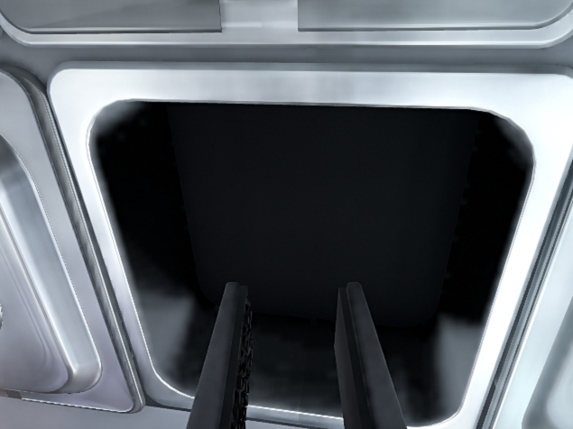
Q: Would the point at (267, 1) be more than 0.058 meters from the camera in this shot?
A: Yes.
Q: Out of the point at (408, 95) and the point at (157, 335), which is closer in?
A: Closer: the point at (408, 95)
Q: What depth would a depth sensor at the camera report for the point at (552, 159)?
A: Depth: 0.121 meters.
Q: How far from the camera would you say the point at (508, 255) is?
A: Close to 0.140 meters.
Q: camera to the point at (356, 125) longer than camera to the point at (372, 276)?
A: No.
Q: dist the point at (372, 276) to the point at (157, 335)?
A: approx 0.115 meters
